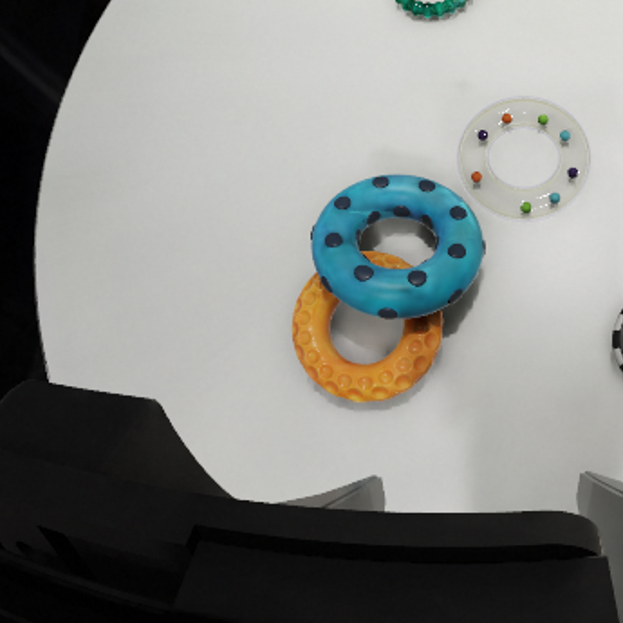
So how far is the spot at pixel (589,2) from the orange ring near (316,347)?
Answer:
Approx. 0.305 m.
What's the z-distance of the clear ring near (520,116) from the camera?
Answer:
Approx. 0.322 m.
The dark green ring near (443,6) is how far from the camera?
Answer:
Approx. 0.365 m.
